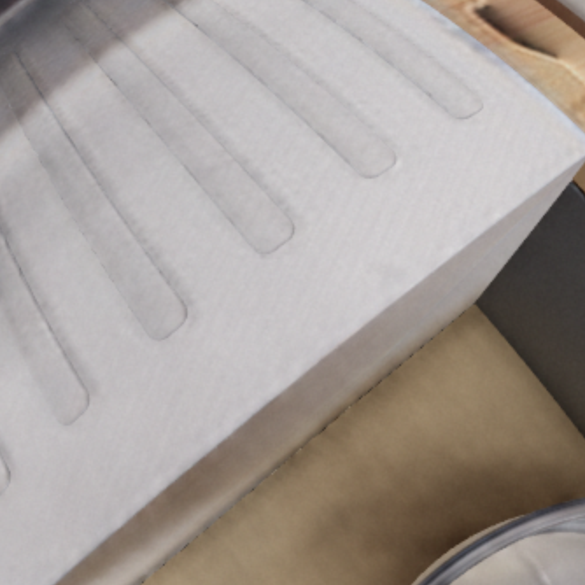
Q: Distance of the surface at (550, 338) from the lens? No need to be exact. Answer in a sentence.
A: The surface at (550, 338) sits about 12cm away.
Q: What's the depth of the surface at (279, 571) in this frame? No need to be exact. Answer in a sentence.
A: It's 14cm away.
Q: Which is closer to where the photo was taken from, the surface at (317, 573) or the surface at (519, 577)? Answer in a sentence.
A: The surface at (519, 577) is closer.
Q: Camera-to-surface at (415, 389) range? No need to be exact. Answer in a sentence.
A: I'd say 15cm.
